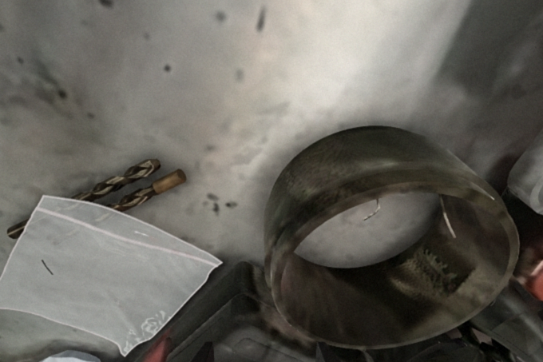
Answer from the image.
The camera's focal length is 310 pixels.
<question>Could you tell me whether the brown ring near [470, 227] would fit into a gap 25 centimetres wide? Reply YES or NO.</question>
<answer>YES</answer>
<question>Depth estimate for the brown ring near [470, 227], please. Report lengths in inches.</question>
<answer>The estimated depth of the brown ring near [470, 227] from the camera is 6.2 inches.</answer>
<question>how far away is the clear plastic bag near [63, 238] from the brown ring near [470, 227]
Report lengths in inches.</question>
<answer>The straight-line distance between the brown ring near [470, 227] and the clear plastic bag near [63, 238] is 8.9 inches.</answer>
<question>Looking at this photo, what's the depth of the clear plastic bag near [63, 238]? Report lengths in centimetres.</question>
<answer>From the viewpoint of this photo, the clear plastic bag near [63, 238] is 18.1 centimetres away.</answer>
